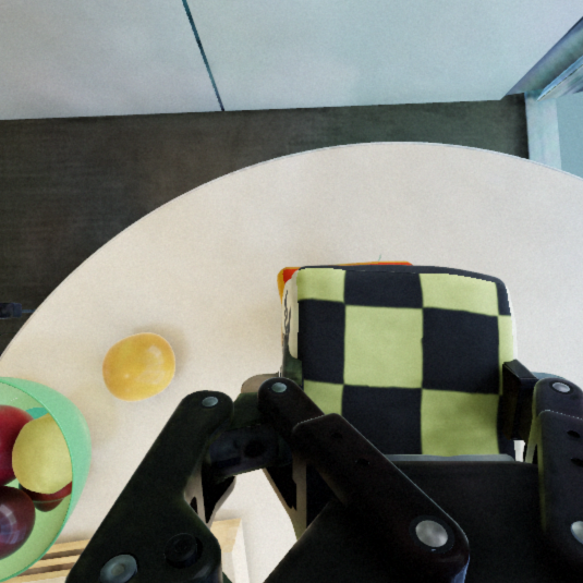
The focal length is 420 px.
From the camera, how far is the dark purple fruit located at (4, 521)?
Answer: Approximately 31.8 centimetres.
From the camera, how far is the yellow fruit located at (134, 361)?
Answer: Approximately 34.6 centimetres.
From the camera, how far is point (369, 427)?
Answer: Approximately 13.4 centimetres.
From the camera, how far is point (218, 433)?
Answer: Approximately 10.5 centimetres.
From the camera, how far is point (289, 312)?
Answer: Approximately 15.0 centimetres.
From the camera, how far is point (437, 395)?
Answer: Approximately 13.5 centimetres.
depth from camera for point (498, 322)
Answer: It's roughly 13.5 centimetres from the lens.
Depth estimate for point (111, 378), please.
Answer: Roughly 34.5 centimetres.
